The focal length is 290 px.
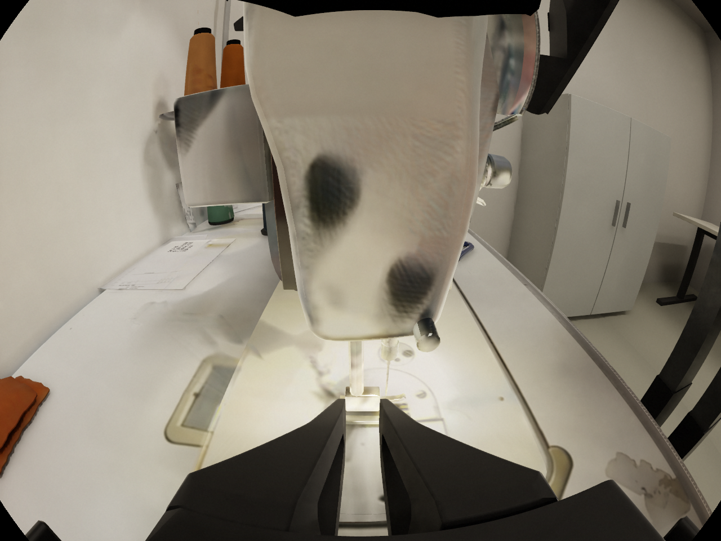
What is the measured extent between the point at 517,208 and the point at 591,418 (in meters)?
1.69

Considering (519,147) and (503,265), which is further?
(519,147)

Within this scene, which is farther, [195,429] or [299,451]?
[195,429]

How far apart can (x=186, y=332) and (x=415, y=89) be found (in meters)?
0.23

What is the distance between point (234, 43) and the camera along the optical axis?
1.356 feet

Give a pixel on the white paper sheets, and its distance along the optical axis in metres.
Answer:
(173, 254), 0.357 metres

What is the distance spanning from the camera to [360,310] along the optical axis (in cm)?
8.7

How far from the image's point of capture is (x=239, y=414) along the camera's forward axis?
0.14 m

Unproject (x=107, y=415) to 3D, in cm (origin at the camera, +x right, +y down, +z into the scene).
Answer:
(-15.5, 8.9, 11.8)

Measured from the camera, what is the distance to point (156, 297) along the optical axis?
0.823ft

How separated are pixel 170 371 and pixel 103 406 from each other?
5.7 cm

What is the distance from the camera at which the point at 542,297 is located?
25.3cm

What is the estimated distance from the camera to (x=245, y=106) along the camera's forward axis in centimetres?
7.1

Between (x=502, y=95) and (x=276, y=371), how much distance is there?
7.46 inches

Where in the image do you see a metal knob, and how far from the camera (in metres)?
(501, 180), 0.123 metres

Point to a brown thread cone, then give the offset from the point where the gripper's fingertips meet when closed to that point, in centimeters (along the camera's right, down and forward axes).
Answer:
[199,49], offset (-24.6, -39.0, 20.8)

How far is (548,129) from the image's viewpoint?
44.67 inches

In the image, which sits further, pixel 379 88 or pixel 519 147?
pixel 519 147

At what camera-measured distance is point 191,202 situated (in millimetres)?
84

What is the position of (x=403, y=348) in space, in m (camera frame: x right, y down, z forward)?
(0.029, 0.053, 0.194)
